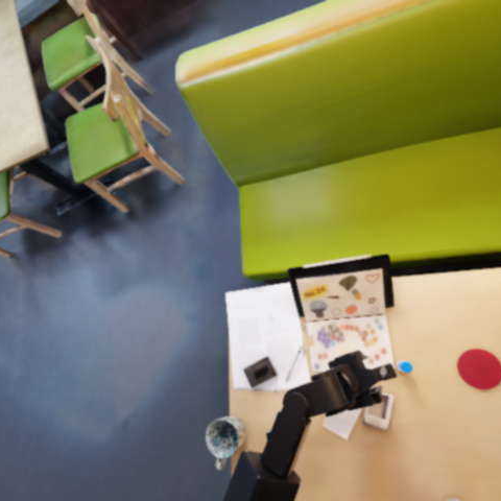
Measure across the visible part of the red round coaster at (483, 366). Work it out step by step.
Actual size ≈ 9.1 cm
Edge pixels: (480, 348), (480, 389)
Apparent size = 389 - 348 = 41 px
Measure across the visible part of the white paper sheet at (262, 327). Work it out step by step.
Actual size ≈ 28.7 cm
Edge pixels: (256, 288), (273, 392)
Apparent size = sqrt((273 - 256)^2 + (392 - 288)^2) = 105 px
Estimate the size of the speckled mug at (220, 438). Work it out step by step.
Actual size ≈ 8.6 cm
Edge pixels: (207, 428), (235, 450)
Apparent size = sqrt((235 - 207)^2 + (450 - 428)^2) = 36 px
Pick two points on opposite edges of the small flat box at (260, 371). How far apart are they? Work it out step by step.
Actual size ≈ 8.0 cm
Edge pixels: (247, 378), (273, 365)
Apparent size = sqrt((273 - 247)^2 + (378 - 365)^2) = 29 px
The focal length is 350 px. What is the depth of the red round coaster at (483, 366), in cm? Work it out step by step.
Depth = focal length * actual size / apparent size = 350 * 9.1 / 41 = 77.7 cm
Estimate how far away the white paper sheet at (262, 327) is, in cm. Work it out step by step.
Depth = focal length * actual size / apparent size = 350 * 28.7 / 105 = 95.7 cm
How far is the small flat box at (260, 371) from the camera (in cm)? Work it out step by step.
Depth = focal length * actual size / apparent size = 350 * 8.0 / 29 = 96.6 cm
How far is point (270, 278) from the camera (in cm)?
140.4
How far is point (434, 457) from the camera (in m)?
0.792
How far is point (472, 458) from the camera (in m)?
0.771
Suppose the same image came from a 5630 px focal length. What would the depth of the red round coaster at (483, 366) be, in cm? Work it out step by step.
Depth = focal length * actual size / apparent size = 5630 * 9.1 / 41 = 1249.6 cm
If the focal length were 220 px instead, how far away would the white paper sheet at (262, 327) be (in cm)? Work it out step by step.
Depth = focal length * actual size / apparent size = 220 * 28.7 / 105 = 60.1 cm
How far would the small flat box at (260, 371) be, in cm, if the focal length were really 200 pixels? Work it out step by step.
Depth = focal length * actual size / apparent size = 200 * 8.0 / 29 = 55.2 cm
